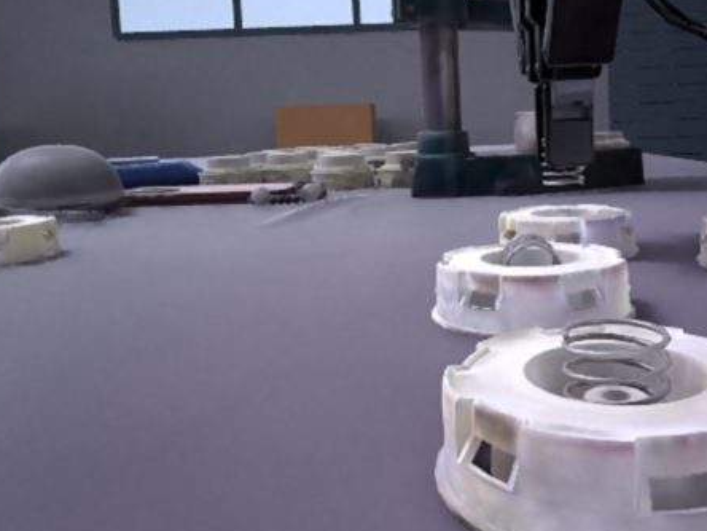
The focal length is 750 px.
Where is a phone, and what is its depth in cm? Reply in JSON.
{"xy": [137, 196], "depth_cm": 63.6}
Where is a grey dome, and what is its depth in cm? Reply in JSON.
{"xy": [82, 195], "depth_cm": 55.5}
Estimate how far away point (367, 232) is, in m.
0.440
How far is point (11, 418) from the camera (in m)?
0.171
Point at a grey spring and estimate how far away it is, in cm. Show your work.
Pixel: (644, 324)
Edge pixels: (567, 361), (669, 361)
Apparent span = 669 - 567 = 102 px
True span ≈ 1.9 cm
Depth = focal length * true span / apparent span = 750 * 1.9 / 102 = 14.0 cm
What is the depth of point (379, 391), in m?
0.179
